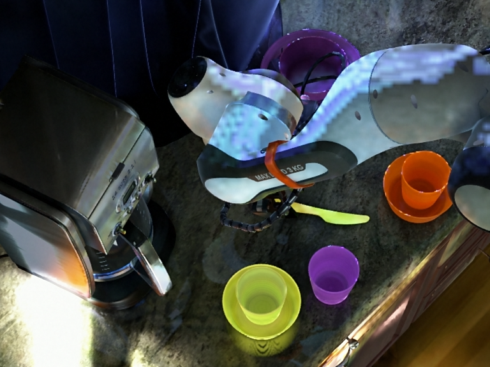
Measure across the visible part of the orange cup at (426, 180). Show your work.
True size ≈ 9.6 cm
Edge pixels: (426, 151), (426, 208)
Size in the image = 208 − 151 = 57 px
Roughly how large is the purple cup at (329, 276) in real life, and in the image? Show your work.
True size ≈ 9.4 cm
Edge pixels: (318, 299), (344, 247)
Size in the image = √((344 − 318)² + (299 − 247)²) = 58 px
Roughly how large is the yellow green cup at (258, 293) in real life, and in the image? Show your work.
True size ≈ 7.6 cm
Edge pixels: (236, 286), (283, 302)
Size in the image = √((283 − 236)² + (302 − 286)²) = 50 px
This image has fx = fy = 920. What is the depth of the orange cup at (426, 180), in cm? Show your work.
Depth = focal length × true size ÷ size in the image = 920 × 9.6 ÷ 57 = 154.9 cm
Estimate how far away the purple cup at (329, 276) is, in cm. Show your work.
Depth = focal length × true size ÷ size in the image = 920 × 9.4 ÷ 58 = 149.1 cm
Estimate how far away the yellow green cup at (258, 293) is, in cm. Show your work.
Depth = focal length × true size ÷ size in the image = 920 × 7.6 ÷ 50 = 139.8 cm
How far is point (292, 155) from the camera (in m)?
1.08
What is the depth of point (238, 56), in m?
1.59
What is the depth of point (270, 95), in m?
1.20
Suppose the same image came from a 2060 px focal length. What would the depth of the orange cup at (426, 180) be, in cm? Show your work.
Depth = focal length × true size ÷ size in the image = 2060 × 9.6 ÷ 57 = 346.9 cm
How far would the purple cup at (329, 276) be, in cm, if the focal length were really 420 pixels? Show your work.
Depth = focal length × true size ÷ size in the image = 420 × 9.4 ÷ 58 = 68.1 cm
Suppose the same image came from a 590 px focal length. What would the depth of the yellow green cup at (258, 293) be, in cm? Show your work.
Depth = focal length × true size ÷ size in the image = 590 × 7.6 ÷ 50 = 89.7 cm
